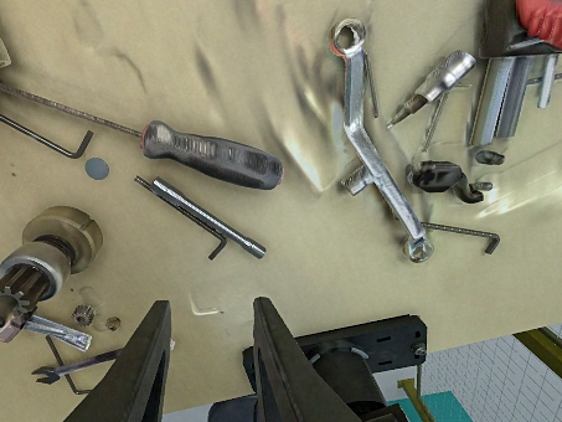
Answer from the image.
depth reading for the silver ring wrench located at x=413, y=228 - 264 mm
depth reading for the silver combination wrench located at x=63, y=370 - 276 mm
lens-to-spot at pixel x=534, y=89 distance - 253 mm
